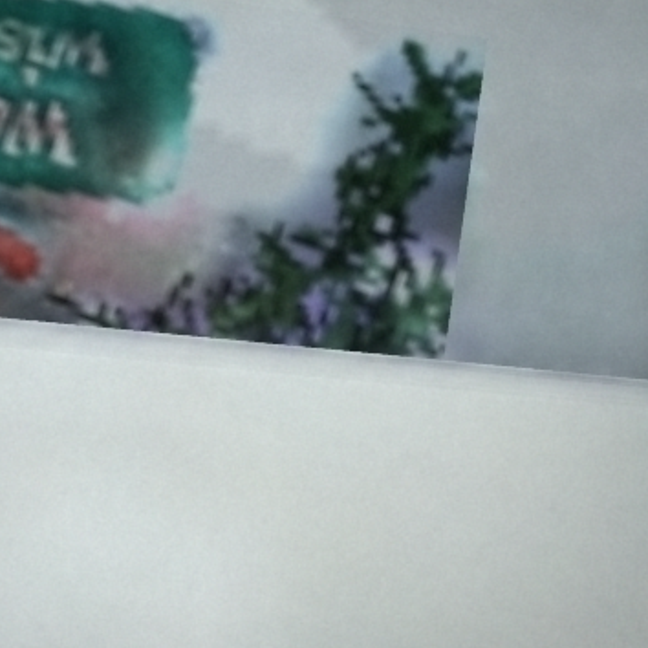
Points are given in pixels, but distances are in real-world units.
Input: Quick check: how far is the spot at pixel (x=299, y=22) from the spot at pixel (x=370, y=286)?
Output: 0.043 meters or so.
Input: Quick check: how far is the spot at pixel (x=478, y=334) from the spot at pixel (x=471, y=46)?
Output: 0.046 meters or so.
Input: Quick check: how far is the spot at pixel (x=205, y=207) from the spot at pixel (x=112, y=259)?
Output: 0.017 meters or so.
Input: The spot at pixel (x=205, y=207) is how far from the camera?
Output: It's about 0.205 meters away.
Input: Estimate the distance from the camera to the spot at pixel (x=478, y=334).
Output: Estimated at 0.210 meters.
